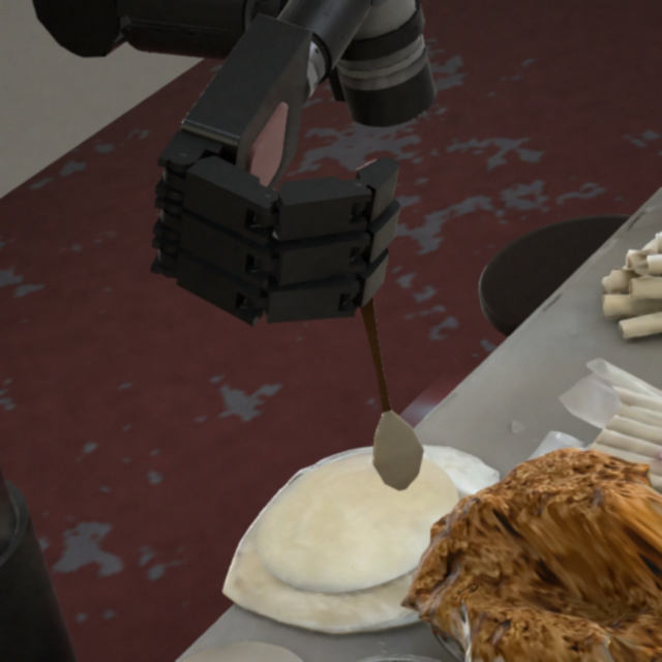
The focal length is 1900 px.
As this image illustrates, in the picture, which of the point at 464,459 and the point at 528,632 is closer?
the point at 528,632

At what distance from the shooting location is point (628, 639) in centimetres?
126.7

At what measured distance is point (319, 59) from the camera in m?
1.28

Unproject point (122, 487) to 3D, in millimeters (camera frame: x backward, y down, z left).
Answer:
(-3092, 255, 339)

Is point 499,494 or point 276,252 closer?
point 276,252

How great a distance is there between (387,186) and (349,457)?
1.632ft

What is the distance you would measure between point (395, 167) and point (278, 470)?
1929 millimetres

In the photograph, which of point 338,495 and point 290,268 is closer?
point 290,268

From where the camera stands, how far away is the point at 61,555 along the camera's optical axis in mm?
2969

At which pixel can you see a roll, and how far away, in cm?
[644,323], 171.4 cm

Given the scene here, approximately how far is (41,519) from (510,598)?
6.009ft

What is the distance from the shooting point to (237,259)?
3.786 ft

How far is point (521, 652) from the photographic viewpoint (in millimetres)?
1266

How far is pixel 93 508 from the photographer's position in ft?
10.03

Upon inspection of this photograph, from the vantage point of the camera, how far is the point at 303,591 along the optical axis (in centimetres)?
149.2

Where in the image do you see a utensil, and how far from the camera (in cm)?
(403, 463), 125.0 cm

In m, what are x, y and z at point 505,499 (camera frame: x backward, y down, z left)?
(-1.352, 0.120, -0.124)

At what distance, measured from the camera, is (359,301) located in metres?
1.20

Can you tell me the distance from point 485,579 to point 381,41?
395mm
